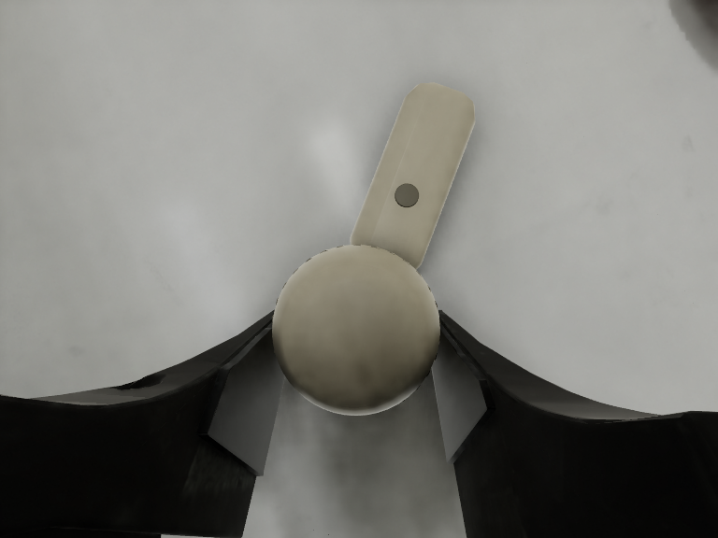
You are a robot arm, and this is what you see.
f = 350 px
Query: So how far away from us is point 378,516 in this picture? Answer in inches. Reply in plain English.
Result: Measured from the camera, point 378,516 is 6.0 in away.
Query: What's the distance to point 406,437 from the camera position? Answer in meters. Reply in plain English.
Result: The z-distance from the camera to point 406,437 is 0.153 m.
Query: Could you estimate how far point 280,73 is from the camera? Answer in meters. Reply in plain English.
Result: In camera coordinates, point 280,73 has a depth of 0.165 m.
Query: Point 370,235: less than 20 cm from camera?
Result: Yes.
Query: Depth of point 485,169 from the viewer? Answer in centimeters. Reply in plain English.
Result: Along the camera's viewing axis, point 485,169 is 15.9 cm out.
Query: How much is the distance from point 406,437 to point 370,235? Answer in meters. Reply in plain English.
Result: From point 406,437 to point 370,235 it is 0.092 m.
